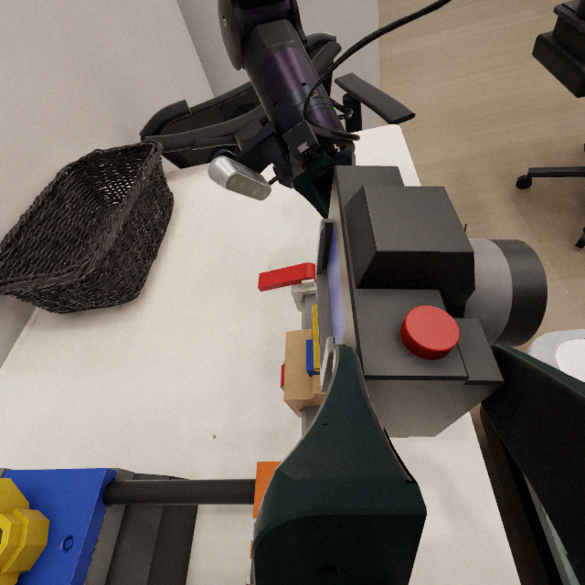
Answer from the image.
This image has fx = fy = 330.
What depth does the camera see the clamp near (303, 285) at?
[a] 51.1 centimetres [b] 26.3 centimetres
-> b
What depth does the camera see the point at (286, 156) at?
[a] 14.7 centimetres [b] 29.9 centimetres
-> b
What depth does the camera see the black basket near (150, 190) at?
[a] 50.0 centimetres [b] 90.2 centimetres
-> a
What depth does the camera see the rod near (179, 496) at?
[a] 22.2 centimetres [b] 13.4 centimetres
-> a
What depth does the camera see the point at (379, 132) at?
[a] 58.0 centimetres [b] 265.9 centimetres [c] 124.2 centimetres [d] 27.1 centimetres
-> a
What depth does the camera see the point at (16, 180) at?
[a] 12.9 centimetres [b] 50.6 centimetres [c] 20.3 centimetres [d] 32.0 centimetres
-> b
